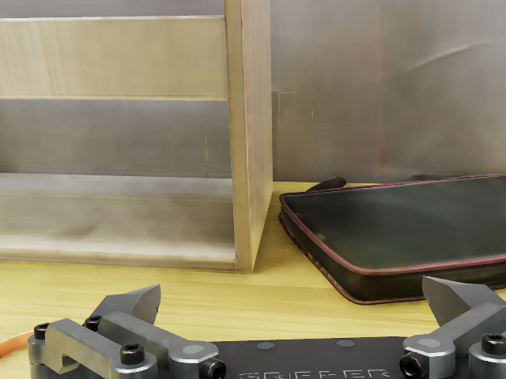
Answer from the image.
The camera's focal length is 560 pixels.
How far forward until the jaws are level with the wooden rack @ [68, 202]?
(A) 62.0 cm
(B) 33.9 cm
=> B
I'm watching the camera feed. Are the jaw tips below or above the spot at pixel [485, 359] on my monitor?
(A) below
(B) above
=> B
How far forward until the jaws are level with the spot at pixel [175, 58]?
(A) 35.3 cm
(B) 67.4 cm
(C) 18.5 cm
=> C
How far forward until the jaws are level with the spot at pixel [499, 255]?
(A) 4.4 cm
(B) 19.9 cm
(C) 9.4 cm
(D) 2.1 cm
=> B
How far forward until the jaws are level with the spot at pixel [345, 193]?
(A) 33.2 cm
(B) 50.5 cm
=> A
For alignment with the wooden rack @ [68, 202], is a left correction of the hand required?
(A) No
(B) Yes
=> B
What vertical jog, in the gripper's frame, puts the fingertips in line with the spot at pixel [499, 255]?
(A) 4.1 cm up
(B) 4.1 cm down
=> B
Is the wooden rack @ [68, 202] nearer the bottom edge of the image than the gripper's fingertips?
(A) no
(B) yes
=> A
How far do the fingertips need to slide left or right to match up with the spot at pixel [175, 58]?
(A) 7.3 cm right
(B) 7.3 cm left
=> B
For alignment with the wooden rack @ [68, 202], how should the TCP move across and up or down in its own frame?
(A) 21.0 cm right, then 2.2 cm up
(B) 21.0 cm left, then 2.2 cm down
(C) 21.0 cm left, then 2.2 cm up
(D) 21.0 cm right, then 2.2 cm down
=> B
